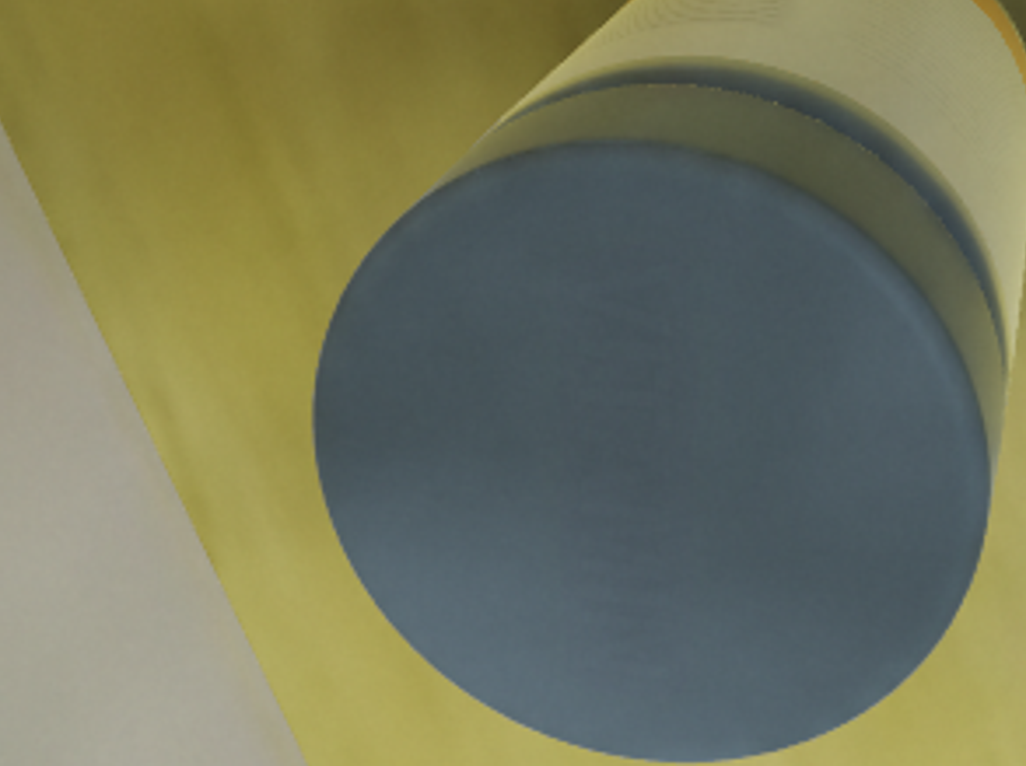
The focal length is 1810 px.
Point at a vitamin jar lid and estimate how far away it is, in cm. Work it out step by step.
Pixel: (681, 316)
Edges: (430, 187), (915, 671)
Apparent size = √((915 - 430)² + (671 - 187)²) = 685 px
Physical size ≈ 4.9 cm
Depth = focal length · physical size / apparent size = 1810 · 4.9 / 685 = 12.9 cm
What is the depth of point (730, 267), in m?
0.122
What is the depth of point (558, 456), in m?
0.133
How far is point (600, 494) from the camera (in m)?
0.133
